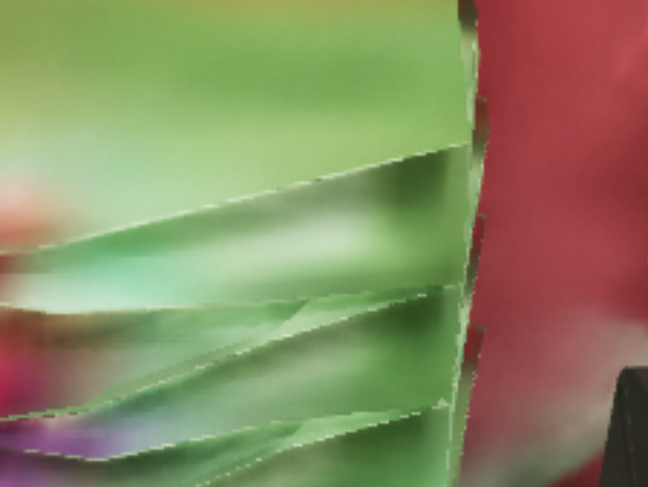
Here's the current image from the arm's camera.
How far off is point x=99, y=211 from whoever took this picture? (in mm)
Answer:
about 84 millimetres
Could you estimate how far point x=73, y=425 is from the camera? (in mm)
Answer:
about 94 millimetres
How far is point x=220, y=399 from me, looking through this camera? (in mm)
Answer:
about 96 millimetres
